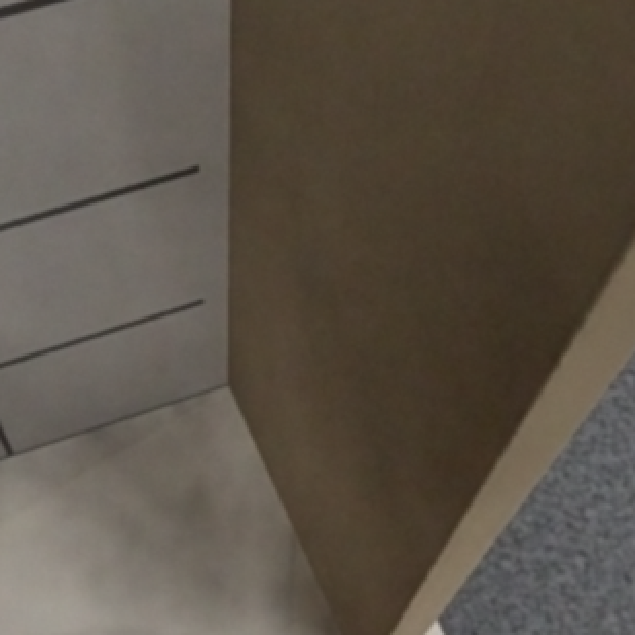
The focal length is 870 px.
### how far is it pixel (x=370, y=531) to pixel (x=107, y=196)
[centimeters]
Straight line: 7.0 cm.

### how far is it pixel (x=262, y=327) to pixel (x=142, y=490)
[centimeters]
Straight line: 5.5 cm.

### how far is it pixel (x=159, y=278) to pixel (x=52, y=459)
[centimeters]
Straight line: 5.8 cm.

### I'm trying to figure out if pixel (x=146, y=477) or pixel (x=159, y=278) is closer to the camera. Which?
Pixel (x=159, y=278), I think.

